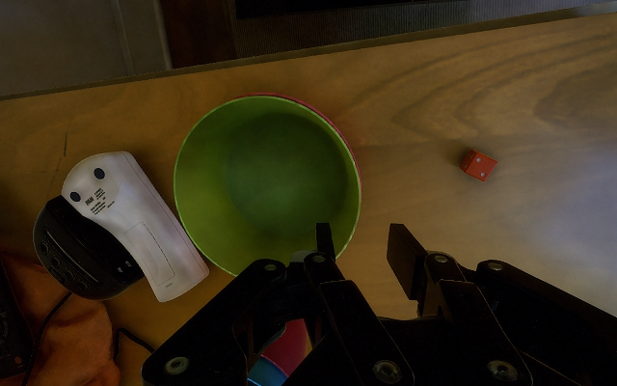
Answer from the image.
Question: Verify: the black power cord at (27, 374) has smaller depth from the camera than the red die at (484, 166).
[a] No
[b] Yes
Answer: a

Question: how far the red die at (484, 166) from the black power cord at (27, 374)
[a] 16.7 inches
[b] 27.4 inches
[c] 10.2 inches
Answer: a

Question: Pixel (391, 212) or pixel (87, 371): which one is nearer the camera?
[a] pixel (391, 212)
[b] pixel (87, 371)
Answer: a

